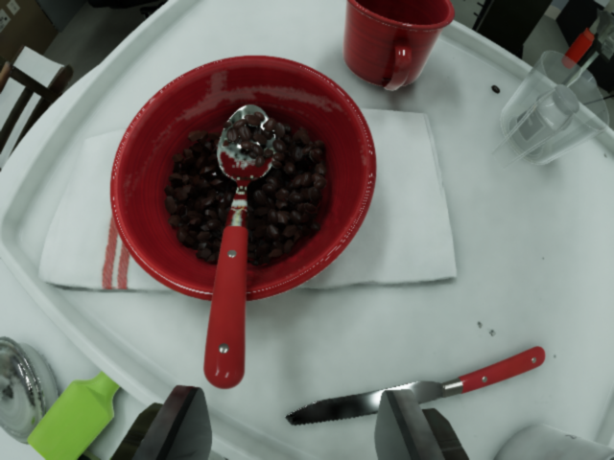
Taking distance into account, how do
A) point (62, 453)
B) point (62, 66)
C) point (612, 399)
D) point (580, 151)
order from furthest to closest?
point (62, 66) → point (580, 151) → point (612, 399) → point (62, 453)

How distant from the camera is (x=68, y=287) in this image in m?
0.209

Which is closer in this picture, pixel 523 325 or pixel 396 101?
pixel 523 325

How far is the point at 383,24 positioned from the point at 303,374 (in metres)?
0.254

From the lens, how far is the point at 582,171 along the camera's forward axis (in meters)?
0.243

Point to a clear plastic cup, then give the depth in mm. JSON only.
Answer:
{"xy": [544, 120], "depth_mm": 168}

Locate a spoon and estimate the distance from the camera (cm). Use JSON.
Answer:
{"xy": [232, 265], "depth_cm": 14.9}

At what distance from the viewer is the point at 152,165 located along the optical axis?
19.8 cm

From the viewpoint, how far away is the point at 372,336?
0.670 ft

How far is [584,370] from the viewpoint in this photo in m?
0.191

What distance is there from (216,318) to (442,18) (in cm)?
27.5

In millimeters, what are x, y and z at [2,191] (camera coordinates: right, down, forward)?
(-354, -45, 238)

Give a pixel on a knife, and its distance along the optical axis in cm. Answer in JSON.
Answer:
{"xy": [341, 412], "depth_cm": 18.7}

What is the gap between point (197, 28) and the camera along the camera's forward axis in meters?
0.281

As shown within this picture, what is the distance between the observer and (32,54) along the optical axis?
0.699m

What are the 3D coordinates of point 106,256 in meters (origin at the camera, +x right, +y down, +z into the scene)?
(-0.157, 0.021, 0.210)

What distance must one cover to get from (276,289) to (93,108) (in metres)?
0.272

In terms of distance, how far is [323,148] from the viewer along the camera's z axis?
219 mm

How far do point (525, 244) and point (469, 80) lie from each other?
0.174m

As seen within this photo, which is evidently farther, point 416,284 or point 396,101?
point 396,101
